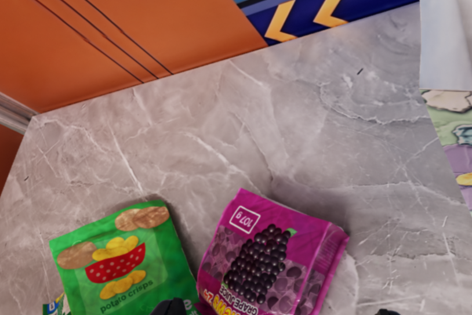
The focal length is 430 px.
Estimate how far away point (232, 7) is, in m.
0.619
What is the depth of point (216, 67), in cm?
70.4
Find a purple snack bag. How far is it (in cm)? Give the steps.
Pixel: (272, 241)
Endpoints: (206, 250), (324, 297)
Size in the image = sqrt((324 - 206)^2 + (297 - 250)^2) = 127 px
True size ≈ 13.7 cm
Depth = focal length * true size / size in the image = 430 * 13.7 / 127 = 46.4 cm
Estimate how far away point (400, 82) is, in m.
0.517
